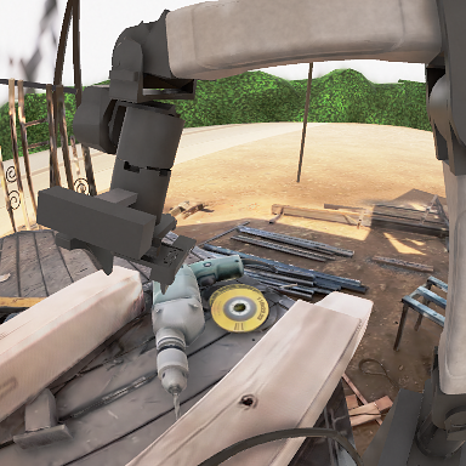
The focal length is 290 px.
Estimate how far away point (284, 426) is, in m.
0.18
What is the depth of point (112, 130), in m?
0.24
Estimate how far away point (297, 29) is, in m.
0.15
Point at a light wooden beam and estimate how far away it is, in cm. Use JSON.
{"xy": [40, 334], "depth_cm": 30.2}
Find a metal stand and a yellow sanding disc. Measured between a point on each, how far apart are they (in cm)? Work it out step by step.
Metal stand: at (421, 307), depth ≈ 107.3 cm
Yellow sanding disc: at (250, 313), depth ≈ 50.3 cm
Difference across the image ≈ 71.4 cm
Depth difference = 107.3 - 50.3 = 57.0 cm
Straight-line distance = √(difference across the image² + depth difference²) = √(71.4² + 57.0²) = 91.4 cm
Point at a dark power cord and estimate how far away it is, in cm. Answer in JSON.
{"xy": [279, 435], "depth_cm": 16.0}
